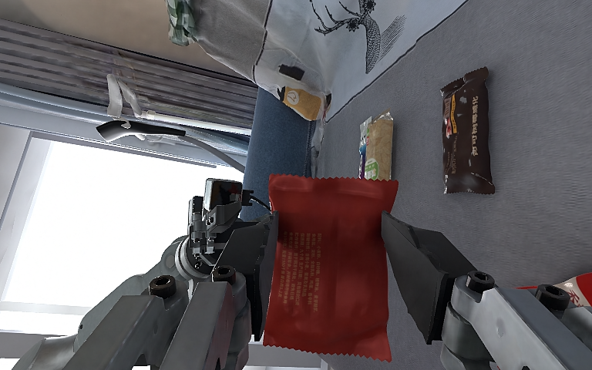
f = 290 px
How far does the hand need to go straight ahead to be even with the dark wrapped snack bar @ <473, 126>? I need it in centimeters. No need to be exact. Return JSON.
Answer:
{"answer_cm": 15}
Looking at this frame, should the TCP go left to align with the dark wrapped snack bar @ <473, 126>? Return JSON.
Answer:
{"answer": false}
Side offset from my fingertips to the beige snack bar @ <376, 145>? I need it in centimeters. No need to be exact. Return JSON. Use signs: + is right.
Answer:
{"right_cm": 9}
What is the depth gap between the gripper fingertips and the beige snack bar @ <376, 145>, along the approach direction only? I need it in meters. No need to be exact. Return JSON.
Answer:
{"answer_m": 0.29}
